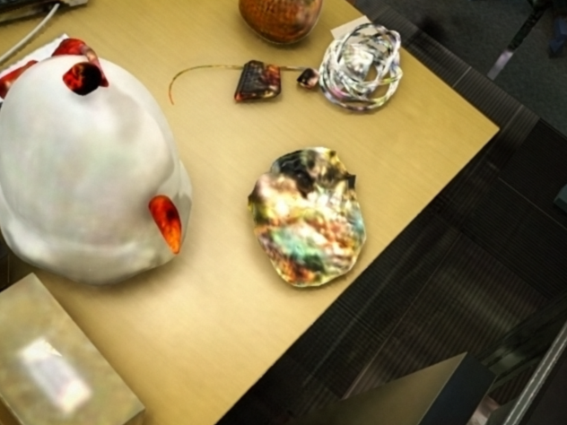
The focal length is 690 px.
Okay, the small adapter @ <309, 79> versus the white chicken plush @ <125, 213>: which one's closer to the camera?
white chicken plush
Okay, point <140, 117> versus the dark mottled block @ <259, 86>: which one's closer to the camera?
point <140, 117>
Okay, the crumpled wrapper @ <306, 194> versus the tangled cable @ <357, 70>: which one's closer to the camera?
crumpled wrapper
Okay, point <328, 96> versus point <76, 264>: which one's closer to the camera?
point <76, 264>
